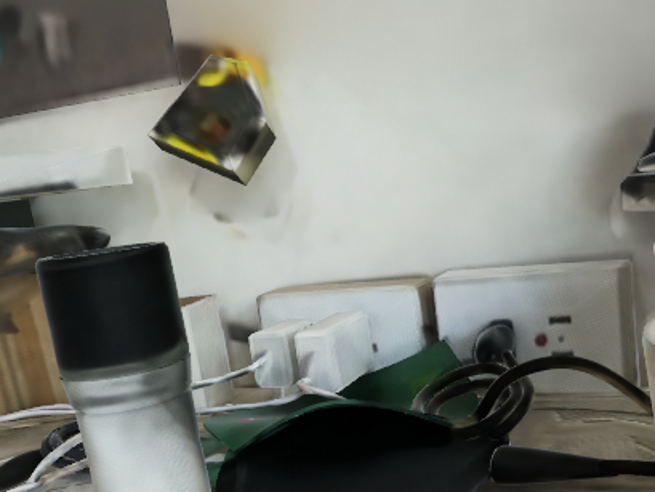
Prompt: Between the black yellow block and the black power cord located at (514, 395), which is nearer the lens?
Response: The black power cord.

Prompt: How far should the jaws open to grab the black yellow block?
Response: About 6.5 centimetres.

